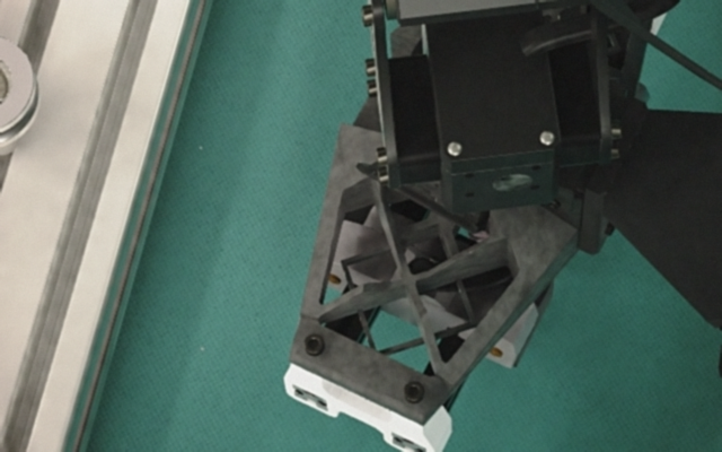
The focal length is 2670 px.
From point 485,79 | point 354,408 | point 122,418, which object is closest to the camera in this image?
point 485,79

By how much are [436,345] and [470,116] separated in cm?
8.0

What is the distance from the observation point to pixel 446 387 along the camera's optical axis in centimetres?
69.3

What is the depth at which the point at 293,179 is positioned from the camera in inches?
32.97

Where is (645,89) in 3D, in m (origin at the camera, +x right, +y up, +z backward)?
(0.079, 0.038, -0.740)

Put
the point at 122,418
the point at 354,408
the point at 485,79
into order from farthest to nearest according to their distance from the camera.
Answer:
the point at 122,418 > the point at 354,408 > the point at 485,79

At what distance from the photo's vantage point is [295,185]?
2.745ft

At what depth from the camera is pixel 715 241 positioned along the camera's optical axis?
65.2 cm

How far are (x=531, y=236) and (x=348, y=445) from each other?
0.138 m

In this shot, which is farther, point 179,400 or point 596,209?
point 179,400

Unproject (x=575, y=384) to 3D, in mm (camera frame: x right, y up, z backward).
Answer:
(65, -48, -808)

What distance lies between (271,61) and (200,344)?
97mm

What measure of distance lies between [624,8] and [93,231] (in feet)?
0.816

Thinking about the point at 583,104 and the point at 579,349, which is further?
the point at 579,349

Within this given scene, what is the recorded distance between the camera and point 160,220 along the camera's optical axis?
834mm

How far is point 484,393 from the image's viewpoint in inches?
31.81

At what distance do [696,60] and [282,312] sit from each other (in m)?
0.154

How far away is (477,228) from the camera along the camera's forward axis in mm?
669

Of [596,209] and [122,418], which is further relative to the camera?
[122,418]

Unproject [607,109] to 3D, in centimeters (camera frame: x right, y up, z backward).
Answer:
(5.9, 2.8, -63.8)

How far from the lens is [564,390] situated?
0.807m

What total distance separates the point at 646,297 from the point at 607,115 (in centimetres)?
18.7

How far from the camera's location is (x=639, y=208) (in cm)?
66.2
